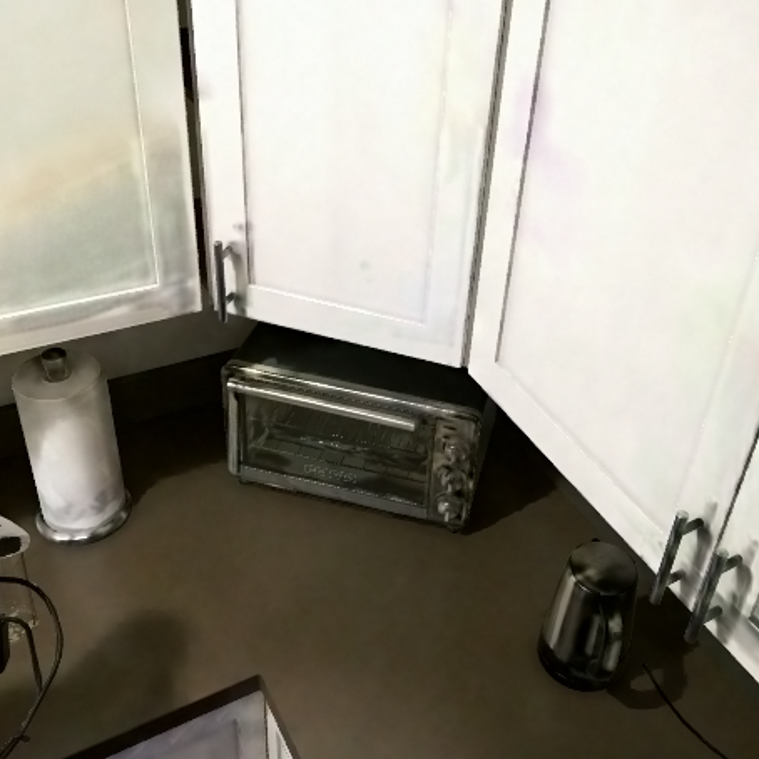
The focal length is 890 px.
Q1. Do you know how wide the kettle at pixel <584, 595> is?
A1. ~0.12 m.

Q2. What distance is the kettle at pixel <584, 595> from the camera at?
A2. ~1.26 m.

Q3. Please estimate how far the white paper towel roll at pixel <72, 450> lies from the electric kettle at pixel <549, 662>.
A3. ~0.80 m.

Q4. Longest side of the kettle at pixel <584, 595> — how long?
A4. ~0.19 m.

